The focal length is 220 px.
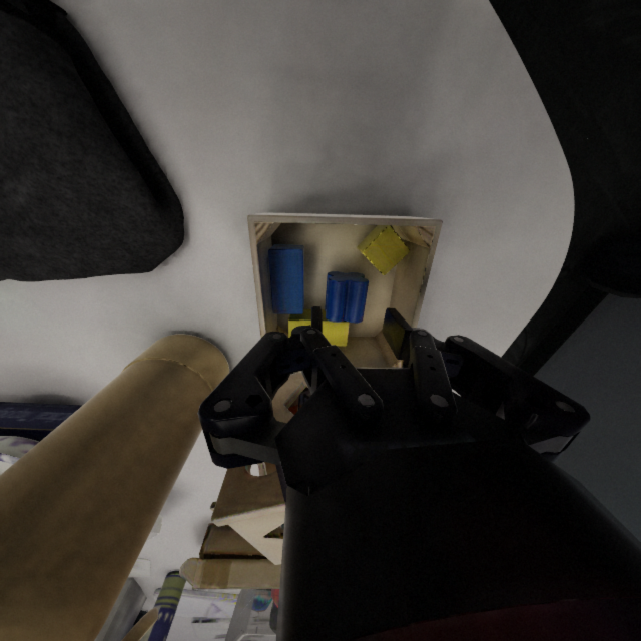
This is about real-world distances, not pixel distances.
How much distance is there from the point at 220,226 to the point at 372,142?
0.148 metres

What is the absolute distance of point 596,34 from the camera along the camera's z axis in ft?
2.193

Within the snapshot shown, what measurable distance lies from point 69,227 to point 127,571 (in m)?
0.229

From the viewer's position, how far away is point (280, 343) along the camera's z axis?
112 millimetres

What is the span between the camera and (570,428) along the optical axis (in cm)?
7.7

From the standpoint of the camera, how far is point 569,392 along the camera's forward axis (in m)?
1.017

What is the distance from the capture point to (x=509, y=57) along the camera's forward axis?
0.523 ft

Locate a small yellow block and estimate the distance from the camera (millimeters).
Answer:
[388, 244], 184 millimeters

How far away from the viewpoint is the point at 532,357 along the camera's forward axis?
3.904 feet

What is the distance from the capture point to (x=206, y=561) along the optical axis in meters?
0.389

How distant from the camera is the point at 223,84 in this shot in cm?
16.1

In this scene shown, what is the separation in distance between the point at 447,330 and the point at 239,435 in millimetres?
258

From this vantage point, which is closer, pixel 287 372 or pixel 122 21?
pixel 287 372

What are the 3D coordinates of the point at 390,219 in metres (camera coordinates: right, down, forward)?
(0.047, -0.068, 0.148)

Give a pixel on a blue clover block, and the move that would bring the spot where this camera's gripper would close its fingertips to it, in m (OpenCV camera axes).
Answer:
[345,295], offset (-0.002, -0.019, 0.026)

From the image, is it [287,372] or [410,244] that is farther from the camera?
[410,244]

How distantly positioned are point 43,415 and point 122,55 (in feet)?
1.265

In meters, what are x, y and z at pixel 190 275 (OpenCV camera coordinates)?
(-0.131, -0.045, 0.223)

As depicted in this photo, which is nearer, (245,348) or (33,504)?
(33,504)
